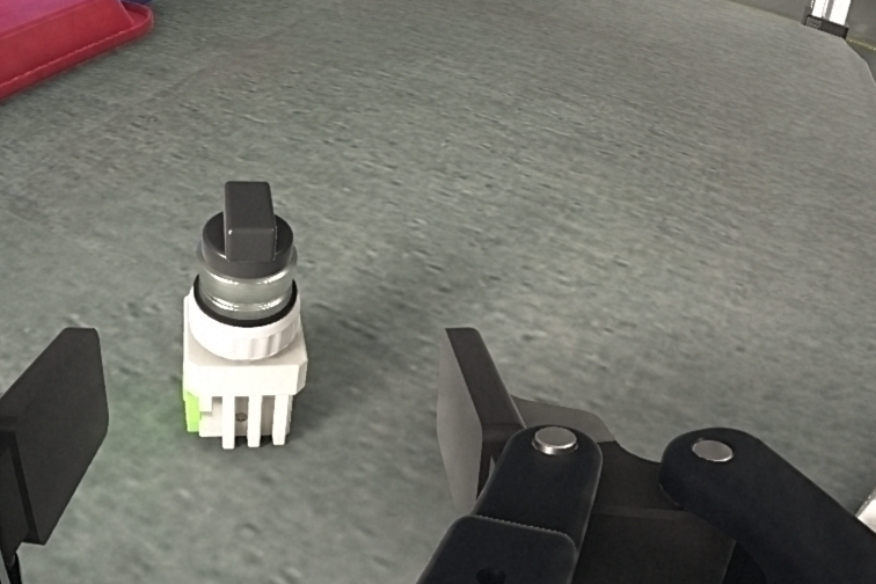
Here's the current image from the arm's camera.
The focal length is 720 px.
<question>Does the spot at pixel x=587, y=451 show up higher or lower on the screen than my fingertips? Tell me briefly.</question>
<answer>The spot at pixel x=587, y=451 is lower in the picture.</answer>
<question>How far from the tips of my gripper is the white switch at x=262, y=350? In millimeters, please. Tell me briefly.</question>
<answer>Roughly 42 millimeters.</answer>
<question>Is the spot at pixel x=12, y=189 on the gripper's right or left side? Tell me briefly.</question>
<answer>From what I can see, left.</answer>
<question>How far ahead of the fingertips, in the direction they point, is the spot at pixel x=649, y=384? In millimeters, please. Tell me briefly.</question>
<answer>Estimated 75 millimeters.</answer>
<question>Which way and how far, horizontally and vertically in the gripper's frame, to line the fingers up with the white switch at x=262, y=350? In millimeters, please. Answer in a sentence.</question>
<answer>Move 6 millimeters left and 14 millimeters down.</answer>
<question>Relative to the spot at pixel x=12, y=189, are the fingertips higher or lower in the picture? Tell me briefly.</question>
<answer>The fingertips are lower in the picture.</answer>
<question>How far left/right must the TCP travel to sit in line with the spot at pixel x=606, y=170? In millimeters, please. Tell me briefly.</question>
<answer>142 millimeters right, approximately.</answer>
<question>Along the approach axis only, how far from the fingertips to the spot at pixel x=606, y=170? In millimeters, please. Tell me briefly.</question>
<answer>202 millimeters along the approach axis.</answer>
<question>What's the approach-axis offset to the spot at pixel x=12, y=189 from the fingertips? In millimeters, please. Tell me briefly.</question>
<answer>Around 170 millimeters to go.</answer>
